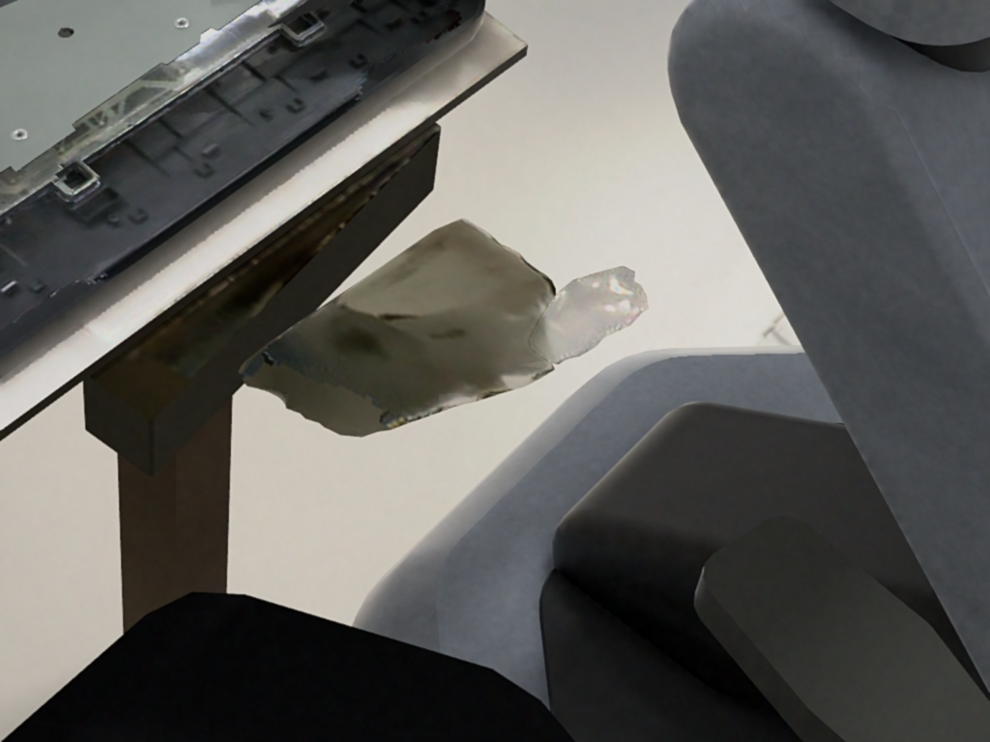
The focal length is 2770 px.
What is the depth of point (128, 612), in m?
1.880
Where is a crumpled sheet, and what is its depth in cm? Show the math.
Position in the image: (399, 331)
Edges: (398, 254), (480, 399)
Span in pixels = sqrt((480 - 398)**2 + (399 - 254)**2) = 167 px
Real span ~ 8.2 cm
Distance = focal length * real span / span in pixels = 2770 * 8.2 / 167 = 136.0 cm
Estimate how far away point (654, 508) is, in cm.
161.7
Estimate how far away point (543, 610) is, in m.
1.675
